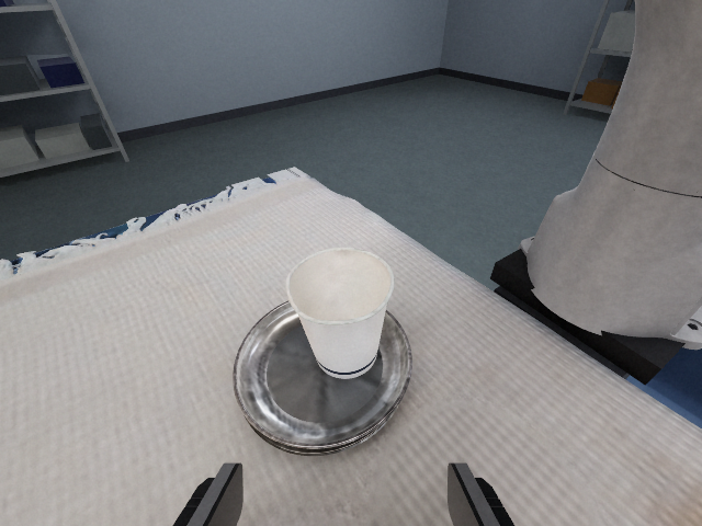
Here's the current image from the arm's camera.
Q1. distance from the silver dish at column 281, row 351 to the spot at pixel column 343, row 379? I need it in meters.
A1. 0.062 meters.

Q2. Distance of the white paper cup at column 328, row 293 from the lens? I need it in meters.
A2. 0.280 meters.

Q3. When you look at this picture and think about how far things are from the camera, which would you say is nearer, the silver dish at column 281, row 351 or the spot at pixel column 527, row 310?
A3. The silver dish at column 281, row 351.

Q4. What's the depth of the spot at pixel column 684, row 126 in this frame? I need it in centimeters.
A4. 22.3 centimeters.

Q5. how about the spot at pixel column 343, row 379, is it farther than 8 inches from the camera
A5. Yes.

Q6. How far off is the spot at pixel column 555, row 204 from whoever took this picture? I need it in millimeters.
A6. 354 millimeters.

